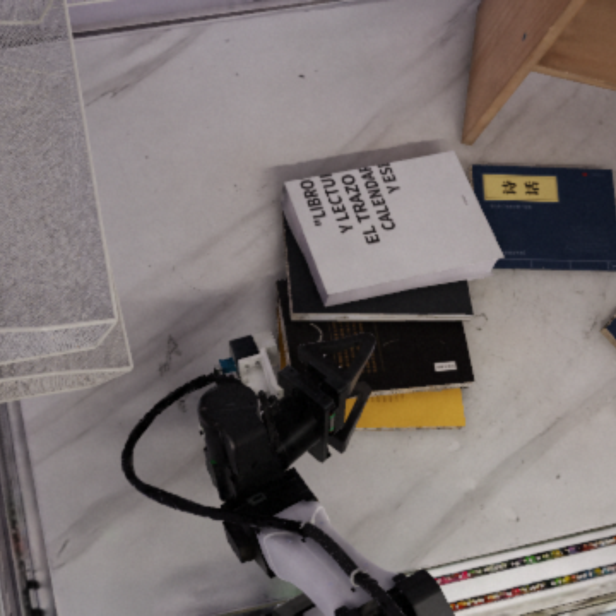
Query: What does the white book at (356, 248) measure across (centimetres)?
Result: 22 cm
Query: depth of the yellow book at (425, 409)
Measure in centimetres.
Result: 130 cm
